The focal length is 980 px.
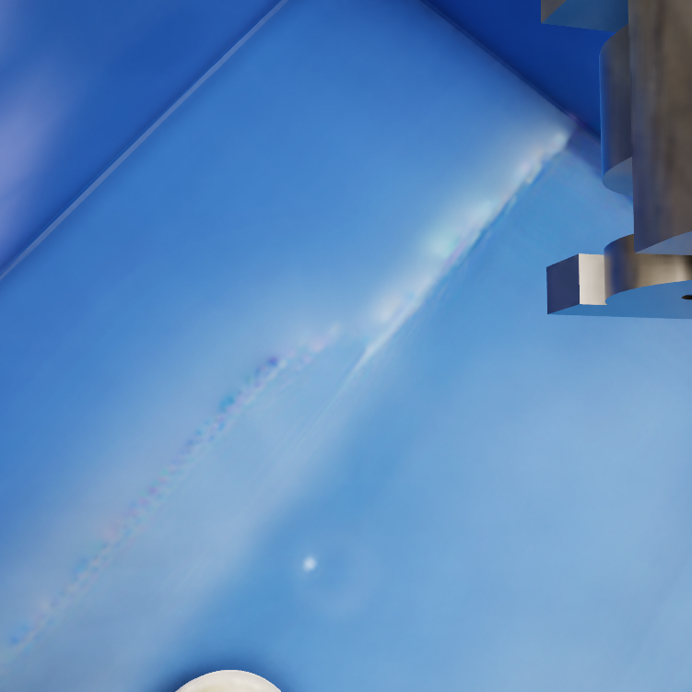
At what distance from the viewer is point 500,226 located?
0.328m

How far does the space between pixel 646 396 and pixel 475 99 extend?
116 millimetres

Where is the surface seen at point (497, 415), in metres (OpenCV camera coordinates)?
(0.046, 0.021, 0.302)

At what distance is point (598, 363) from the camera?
1.048 ft

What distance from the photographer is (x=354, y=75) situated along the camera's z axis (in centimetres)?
33.6

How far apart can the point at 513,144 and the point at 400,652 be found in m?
0.176

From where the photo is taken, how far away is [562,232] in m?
0.334

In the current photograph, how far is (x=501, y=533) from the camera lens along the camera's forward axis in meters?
0.289

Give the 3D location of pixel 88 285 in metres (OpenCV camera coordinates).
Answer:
(-0.074, -0.017, 0.284)

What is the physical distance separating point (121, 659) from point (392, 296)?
13.5 centimetres

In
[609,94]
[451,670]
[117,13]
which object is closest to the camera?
[609,94]

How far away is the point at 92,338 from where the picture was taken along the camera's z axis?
0.911ft

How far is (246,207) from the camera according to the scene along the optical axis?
306 mm

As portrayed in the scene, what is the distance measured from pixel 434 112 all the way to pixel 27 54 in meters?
0.161

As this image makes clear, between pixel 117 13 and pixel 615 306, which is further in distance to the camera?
pixel 117 13

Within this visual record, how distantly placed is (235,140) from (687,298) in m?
0.263

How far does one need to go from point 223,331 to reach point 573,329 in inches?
4.50

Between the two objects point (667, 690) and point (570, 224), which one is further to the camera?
point (570, 224)

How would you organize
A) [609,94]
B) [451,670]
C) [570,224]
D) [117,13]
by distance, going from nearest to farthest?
[609,94] < [117,13] < [451,670] < [570,224]

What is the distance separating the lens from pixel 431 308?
310 millimetres

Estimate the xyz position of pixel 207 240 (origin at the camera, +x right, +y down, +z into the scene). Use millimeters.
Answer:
(-42, -32, 299)

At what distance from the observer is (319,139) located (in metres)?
0.323

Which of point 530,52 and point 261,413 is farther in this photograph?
point 530,52
